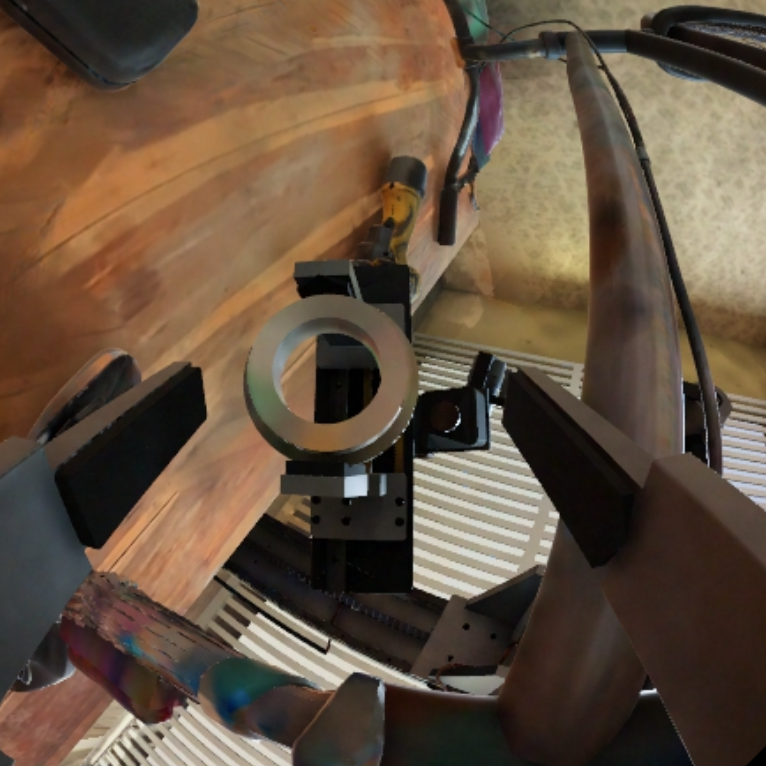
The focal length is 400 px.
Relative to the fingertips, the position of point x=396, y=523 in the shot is lower.
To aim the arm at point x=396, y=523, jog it 1.4cm to the right and 7.0cm down.
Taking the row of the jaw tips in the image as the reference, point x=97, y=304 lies above it.
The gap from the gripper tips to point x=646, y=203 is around 14.1cm.
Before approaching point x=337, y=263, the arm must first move 0.4cm to the left and 2.6cm up.
